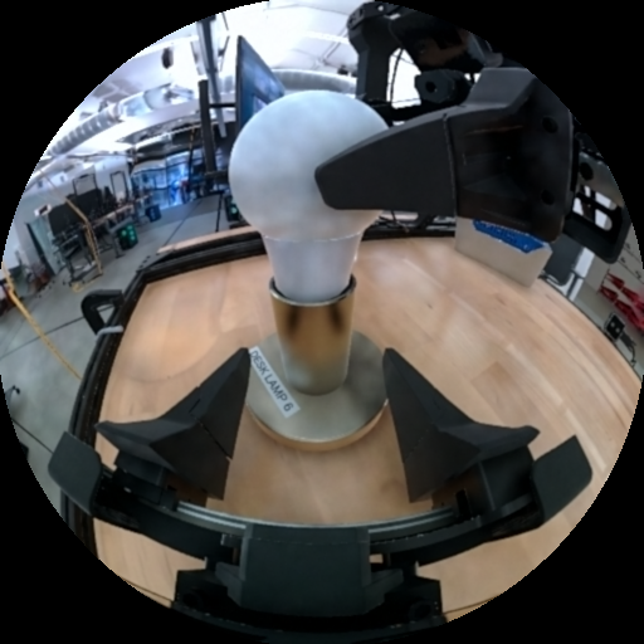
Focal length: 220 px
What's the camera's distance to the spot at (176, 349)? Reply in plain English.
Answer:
The spot at (176, 349) lies at roughly 17.2 cm from the camera.
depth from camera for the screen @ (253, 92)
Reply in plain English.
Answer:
The estimated depth of the screen @ (253, 92) from the camera is 48.9 cm.
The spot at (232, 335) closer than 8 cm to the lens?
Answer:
No
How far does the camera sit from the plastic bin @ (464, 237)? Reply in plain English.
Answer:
The camera sees the plastic bin @ (464, 237) at a depth of 33.0 cm.
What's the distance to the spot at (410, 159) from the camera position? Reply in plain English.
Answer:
The camera sees the spot at (410, 159) at a depth of 3.9 cm.
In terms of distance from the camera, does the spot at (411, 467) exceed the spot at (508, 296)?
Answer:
No
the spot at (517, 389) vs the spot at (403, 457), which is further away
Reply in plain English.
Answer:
In this photo, of the spot at (517, 389) and the spot at (403, 457), the more distant one is the spot at (517, 389).
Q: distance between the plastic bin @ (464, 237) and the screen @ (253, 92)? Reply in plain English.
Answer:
As the crow flies, the plastic bin @ (464, 237) to the screen @ (253, 92) is 87.7 cm.
